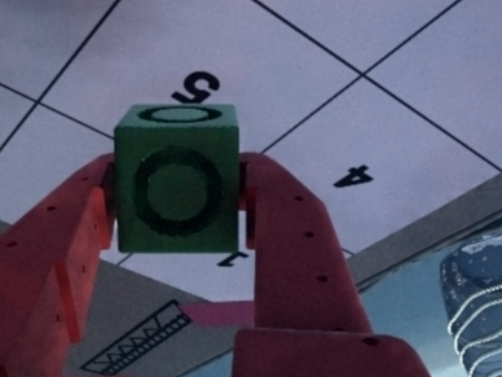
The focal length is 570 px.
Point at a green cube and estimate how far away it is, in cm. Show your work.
Location: (198, 193)
Edges: (115, 178), (239, 178)
Span in pixels = 239 - 115 = 124 px
True span ≈ 2.2 cm
Distance from the camera = focal length × true span / span in pixels = 570 × 2.2 / 124 = 10.1 cm
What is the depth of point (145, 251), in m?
0.10
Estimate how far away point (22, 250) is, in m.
0.08
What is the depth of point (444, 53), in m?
0.14
